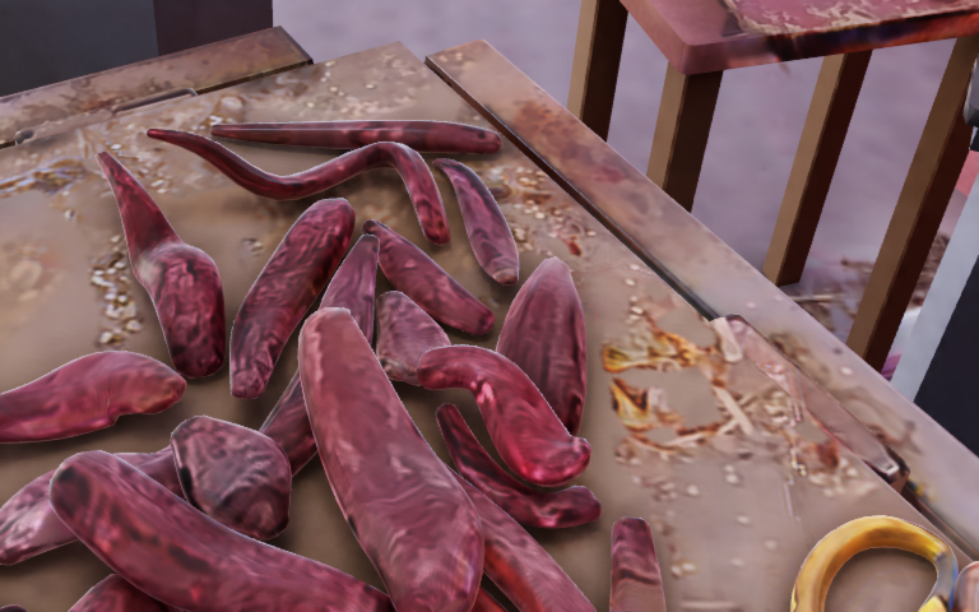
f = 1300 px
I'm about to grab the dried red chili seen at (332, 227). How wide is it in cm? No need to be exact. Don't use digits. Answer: two centimetres
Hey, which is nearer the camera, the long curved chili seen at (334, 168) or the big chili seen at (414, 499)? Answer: the big chili
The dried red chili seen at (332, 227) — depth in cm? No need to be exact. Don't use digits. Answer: fifty-three centimetres
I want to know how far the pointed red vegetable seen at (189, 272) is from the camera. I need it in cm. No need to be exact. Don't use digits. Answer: forty-nine centimetres
